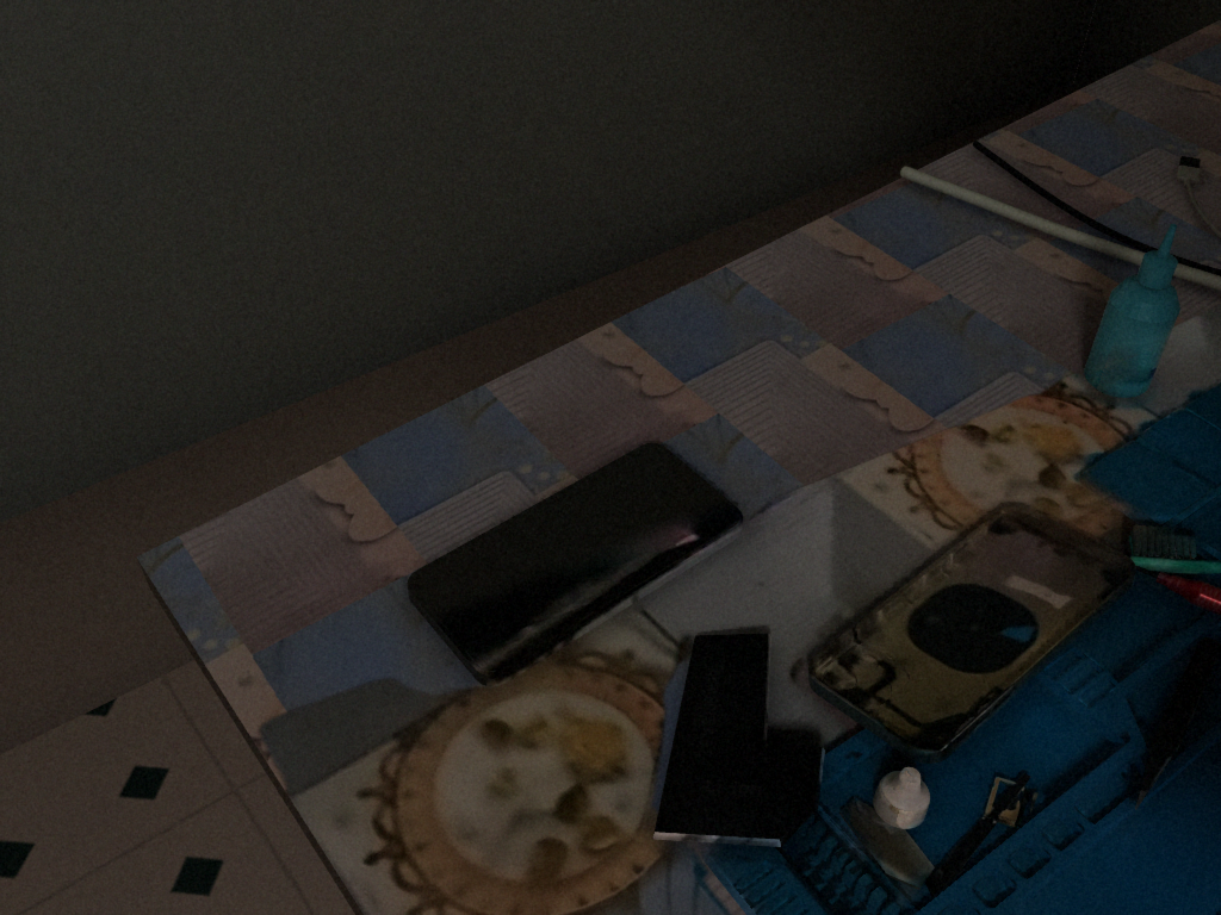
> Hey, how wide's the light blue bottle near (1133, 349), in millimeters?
~34 millimetres.
